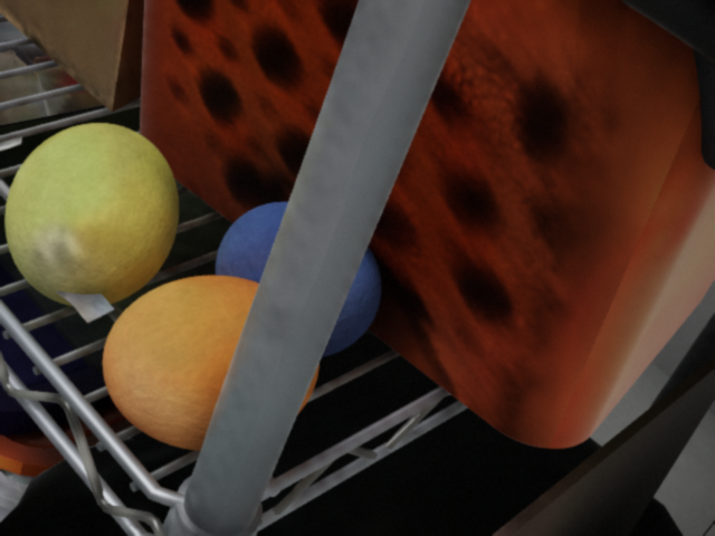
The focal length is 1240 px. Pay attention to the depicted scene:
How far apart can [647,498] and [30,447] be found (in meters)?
0.42

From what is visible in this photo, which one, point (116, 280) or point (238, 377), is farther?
point (116, 280)

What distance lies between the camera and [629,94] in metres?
0.37

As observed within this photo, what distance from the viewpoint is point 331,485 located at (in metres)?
0.48

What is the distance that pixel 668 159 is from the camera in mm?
388

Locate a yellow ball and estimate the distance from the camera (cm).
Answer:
(67,189), 45.0 cm

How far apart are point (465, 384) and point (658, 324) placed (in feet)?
0.26

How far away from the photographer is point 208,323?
417 mm

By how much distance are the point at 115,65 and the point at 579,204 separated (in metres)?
0.25

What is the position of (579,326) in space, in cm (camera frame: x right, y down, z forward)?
(7.9, 2.1, 44.3)

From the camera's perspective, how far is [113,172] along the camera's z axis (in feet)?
1.50

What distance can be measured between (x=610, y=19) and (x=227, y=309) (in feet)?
0.52

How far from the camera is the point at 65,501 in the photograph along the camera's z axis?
77.1 centimetres

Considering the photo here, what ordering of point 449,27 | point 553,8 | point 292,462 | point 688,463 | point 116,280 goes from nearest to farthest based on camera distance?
point 449,27, point 553,8, point 116,280, point 292,462, point 688,463

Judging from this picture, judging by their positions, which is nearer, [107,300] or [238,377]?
[238,377]

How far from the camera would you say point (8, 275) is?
935mm

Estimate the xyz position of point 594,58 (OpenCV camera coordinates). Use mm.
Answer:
(71, -63, 373)

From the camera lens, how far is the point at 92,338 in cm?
90.4
